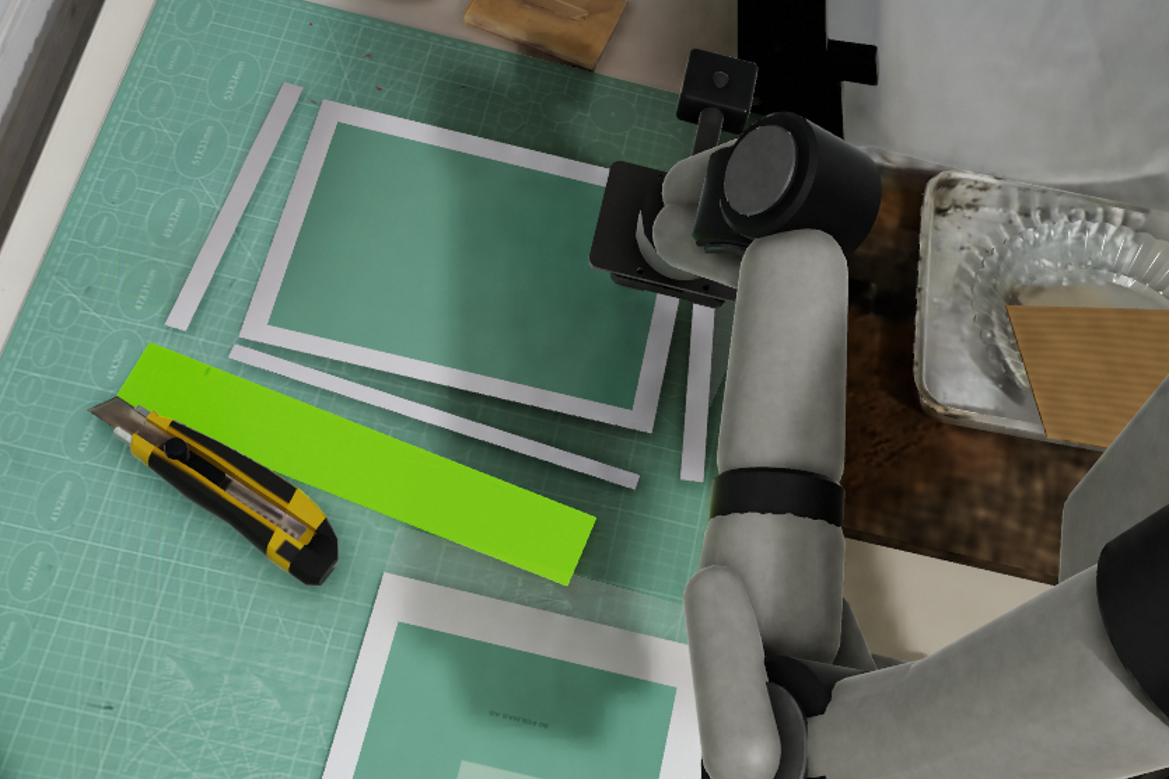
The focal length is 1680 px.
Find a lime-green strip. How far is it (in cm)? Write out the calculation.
Pixel: (304, 447)
Endpoints: (129, 374), (582, 552)
Size in pixels = sqrt((582 - 129)^2 + (552 - 374)^2) = 487 px
Physical size ≈ 30.0 cm
Distance = focal length * physical size / size in pixels = 1680 * 30.0 / 487 = 103.5 cm
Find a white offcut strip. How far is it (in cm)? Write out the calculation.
Pixel: (549, 451)
Endpoints: (231, 350), (636, 482)
Size in pixels = sqrt((636 - 231)^2 + (482 - 350)^2) = 426 px
Physical size ≈ 26.8 cm
Distance = focal length * physical size / size in pixels = 1680 * 26.8 / 426 = 105.7 cm
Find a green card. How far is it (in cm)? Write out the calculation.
Pixel: (350, 257)
Endpoints: (281, 218), (677, 310)
Size in pixels = sqrt((677 - 281)^2 + (310 - 218)^2) = 407 px
Physical size ≈ 26.8 cm
Distance = focal length * physical size / size in pixels = 1680 * 26.8 / 407 = 110.6 cm
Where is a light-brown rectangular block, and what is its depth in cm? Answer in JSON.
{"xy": [585, 10], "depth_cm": 122.6}
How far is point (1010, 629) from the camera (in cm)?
63.7
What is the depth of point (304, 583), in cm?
98.2
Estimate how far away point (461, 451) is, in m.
1.052
